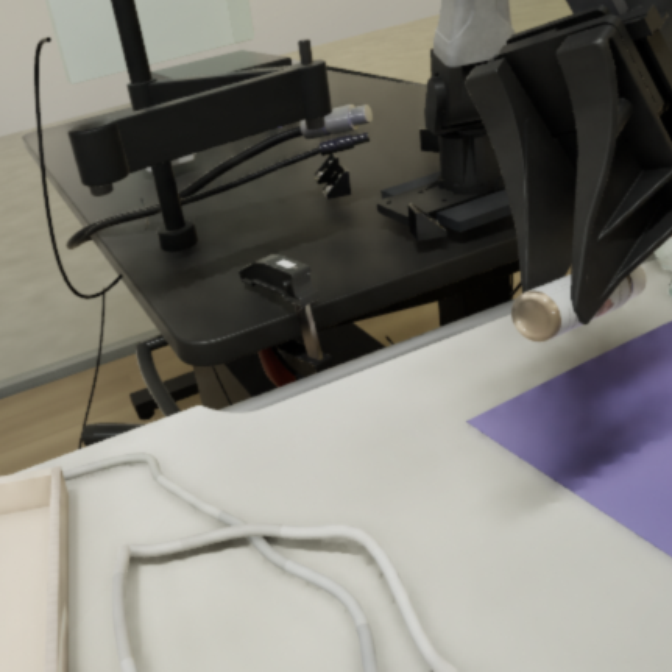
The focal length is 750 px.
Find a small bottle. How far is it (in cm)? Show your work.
Pixel: (530, 311)
Edge pixels: (514, 325), (571, 302)
Apparent size = √((571 - 514)² + (325 - 302)²) = 61 px
Physical size ≈ 2.6 cm
Depth = focal length × physical size / apparent size = 750 × 2.6 / 61 = 32.0 cm
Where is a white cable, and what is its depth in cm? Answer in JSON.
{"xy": [318, 577], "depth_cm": 40.8}
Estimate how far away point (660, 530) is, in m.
0.400
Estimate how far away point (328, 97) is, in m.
0.686
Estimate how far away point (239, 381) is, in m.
1.099
